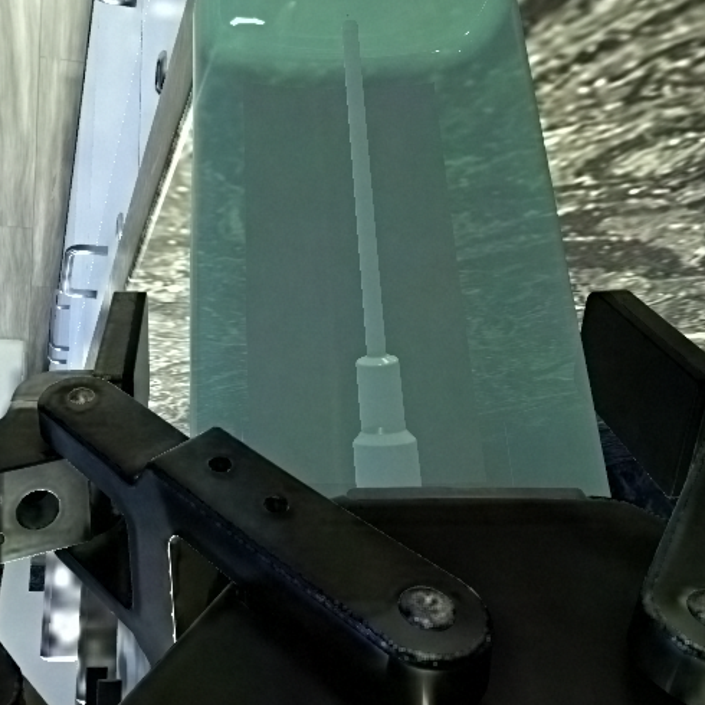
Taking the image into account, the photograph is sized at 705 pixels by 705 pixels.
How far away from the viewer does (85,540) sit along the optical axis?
0.111 meters

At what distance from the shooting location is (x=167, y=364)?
0.477 meters

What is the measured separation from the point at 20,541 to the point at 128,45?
1.715 feet

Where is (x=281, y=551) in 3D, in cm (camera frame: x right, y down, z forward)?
(-0.7, 1.9, 7.9)

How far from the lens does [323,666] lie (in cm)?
7.6

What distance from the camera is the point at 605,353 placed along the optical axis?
0.525ft

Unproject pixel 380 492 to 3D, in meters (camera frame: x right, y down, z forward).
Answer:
(0.003, 0.017, 0.101)

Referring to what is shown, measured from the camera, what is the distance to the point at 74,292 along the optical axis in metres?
0.695

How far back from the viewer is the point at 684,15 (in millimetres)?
209

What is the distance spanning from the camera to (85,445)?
0.322 ft

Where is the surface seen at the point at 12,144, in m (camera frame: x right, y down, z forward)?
(-0.766, -0.469, 1.647)

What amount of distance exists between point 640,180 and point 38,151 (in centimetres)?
166.3

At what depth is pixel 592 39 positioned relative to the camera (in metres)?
0.214

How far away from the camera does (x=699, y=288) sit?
0.407 m
